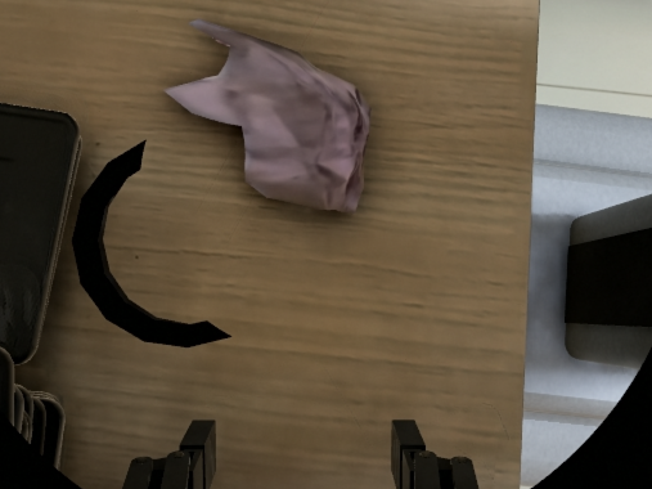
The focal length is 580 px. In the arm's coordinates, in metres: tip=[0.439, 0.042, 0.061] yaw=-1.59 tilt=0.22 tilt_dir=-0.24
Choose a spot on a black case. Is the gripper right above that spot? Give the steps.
Black case: at (52, 434)
Going straight down, the gripper lands at: (298, 414)
Error right in the picture ≈ -0.088 m
Error up in the picture ≈ 0.002 m
Picture right, in the arm's axes = (cos(yaw), sin(yaw)) = (cos(-1.59), sin(-1.59)) = (-0.019, -1.000)
Picture up, in the arm's axes = (-sin(yaw), cos(yaw)) = (1.000, -0.019)
Move = error right × picture right + error up × picture up = -0.088 × (-0.019, -1.000) + 0.002 × (1.000, -0.019) = (0.004, 0.088) m
Goal = tip + move = (0.439, 0.042) + (0.004, 0.088) = (0.443, 0.130) m
Length of the move = √(0.004² + 0.088²) = 0.088 m
Lined up (within 0.02 m)? 0.088 ≥ 0.02, so no
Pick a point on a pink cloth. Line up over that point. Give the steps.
Pink cloth: at (286, 112)
Going straight down, the gripper lands at: (298, 414)
Error right in the picture ≈ -0.007 m
Error up in the picture ≈ 0.129 m
Picture right, in the arm's axes = (cos(yaw), sin(yaw)) = (cos(-1.59), sin(-1.59)) = (-0.019, -1.000)
Picture up, in the arm's axes = (-sin(yaw), cos(yaw)) = (1.000, -0.019)
Move = error right × picture right + error up × picture up = -0.007 × (-0.019, -1.000) + 0.129 × (1.000, -0.019) = (0.129, 0.005) m
Goal = tip + move = (0.439, 0.042) + (0.129, 0.005) = (0.568, 0.047) m
Length of the move = √(0.129² + 0.005²) = 0.129 m
Lined up before the move (within 0.02 m)? 0.129 ≥ 0.02, so no
